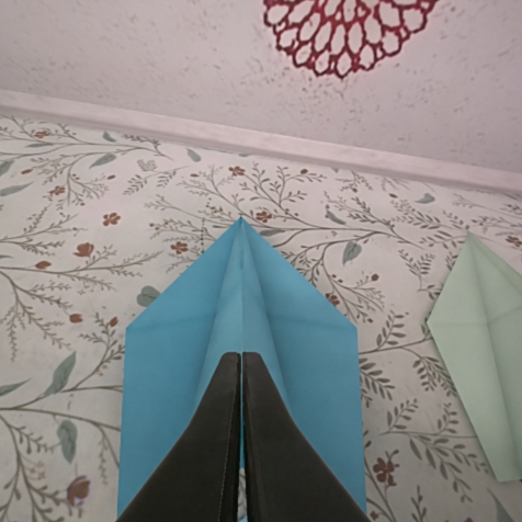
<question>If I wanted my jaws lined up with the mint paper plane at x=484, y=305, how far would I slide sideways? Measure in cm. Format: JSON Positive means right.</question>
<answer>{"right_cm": 20.6}</answer>
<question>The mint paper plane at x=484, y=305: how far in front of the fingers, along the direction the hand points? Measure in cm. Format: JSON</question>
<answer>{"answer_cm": 13.3}</answer>
